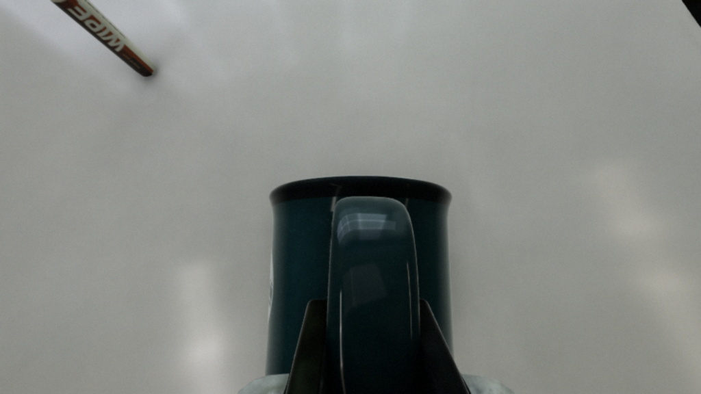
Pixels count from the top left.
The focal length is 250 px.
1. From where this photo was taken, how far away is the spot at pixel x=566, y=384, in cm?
17.9 cm
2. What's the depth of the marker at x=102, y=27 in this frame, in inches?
7.3 in
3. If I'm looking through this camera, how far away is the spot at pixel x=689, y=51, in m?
0.240 m
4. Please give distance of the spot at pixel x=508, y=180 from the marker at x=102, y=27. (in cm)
33.5 cm
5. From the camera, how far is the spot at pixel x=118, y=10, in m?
0.250 m
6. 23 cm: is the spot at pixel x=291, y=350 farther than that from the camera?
no
